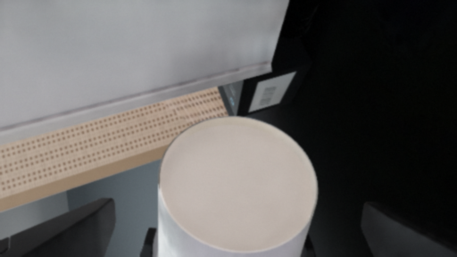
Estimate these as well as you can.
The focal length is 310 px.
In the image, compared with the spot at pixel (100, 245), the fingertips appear higher.
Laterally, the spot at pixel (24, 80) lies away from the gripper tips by 149 mm to the left.
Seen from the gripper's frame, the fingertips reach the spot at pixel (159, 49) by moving 55 mm to the left, 57 mm up and 153 mm forward.
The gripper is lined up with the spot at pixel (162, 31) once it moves 50 mm to the left and 70 mm up.
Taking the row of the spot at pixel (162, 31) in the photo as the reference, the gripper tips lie below it.
